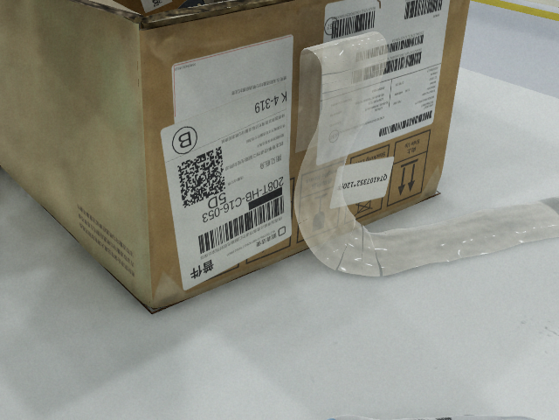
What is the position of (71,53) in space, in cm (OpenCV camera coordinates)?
(-11.0, -8.2, 43.8)

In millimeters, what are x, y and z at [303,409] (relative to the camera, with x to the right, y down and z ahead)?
(12, 96, 400)

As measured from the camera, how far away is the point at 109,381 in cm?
41.0

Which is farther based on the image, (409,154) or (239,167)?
(409,154)

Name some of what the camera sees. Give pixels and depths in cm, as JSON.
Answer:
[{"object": "clear tape strip", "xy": [334, 69], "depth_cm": 43.5}]

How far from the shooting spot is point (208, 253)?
463 mm

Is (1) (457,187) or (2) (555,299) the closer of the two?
(2) (555,299)

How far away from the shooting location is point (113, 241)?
46.9 cm

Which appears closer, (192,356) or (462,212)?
(192,356)

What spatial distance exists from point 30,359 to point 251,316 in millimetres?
119

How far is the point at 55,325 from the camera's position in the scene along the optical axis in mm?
445

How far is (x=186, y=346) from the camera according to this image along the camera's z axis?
435 mm

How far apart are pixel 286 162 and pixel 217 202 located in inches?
1.91

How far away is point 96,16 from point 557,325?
0.30 m

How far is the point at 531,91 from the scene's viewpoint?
2.486 ft

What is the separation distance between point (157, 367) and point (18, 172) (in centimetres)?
21.3

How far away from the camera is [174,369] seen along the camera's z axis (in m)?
0.42

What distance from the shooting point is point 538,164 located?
24.87 inches
